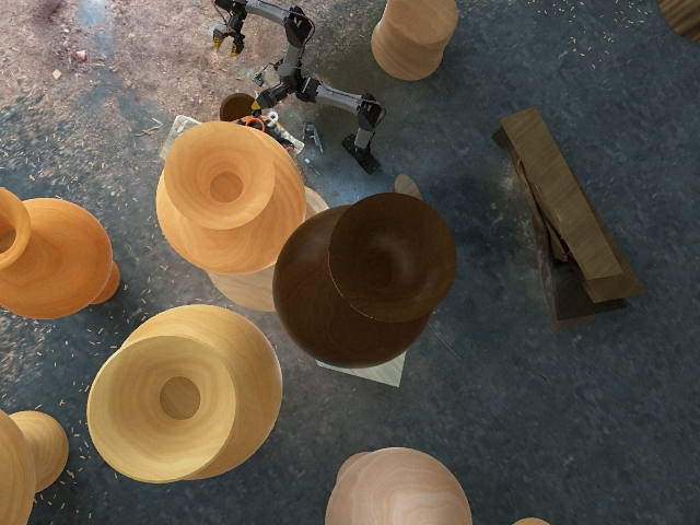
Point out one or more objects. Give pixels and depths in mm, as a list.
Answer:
- large wooden vessel [248, 206]: 1421 mm
- wooden stump [418, 50]: 2424 mm
- dark brown wooden vase [396, 254]: 1440 mm

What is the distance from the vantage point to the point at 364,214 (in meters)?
1.29

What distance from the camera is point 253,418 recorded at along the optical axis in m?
1.53

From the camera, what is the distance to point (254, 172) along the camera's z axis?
1446 millimetres

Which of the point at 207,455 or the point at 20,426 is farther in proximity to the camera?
the point at 20,426

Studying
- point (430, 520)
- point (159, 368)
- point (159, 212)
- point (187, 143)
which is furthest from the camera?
point (159, 212)

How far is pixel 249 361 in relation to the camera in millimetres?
1549

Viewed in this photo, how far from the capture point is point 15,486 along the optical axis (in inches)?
56.93

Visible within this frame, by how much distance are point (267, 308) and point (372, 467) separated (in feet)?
2.19

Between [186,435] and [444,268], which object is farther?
[444,268]

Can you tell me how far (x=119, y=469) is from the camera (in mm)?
1105

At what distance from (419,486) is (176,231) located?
1.05m

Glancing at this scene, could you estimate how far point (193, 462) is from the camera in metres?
1.13

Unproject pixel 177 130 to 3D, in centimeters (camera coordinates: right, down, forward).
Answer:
(-68.5, -52.4, 224.9)

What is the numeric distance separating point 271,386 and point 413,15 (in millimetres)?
1673

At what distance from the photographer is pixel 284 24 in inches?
82.26

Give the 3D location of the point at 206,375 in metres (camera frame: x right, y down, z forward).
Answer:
(-0.303, 0.239, 1.192)

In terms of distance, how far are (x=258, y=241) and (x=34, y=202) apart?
693 mm
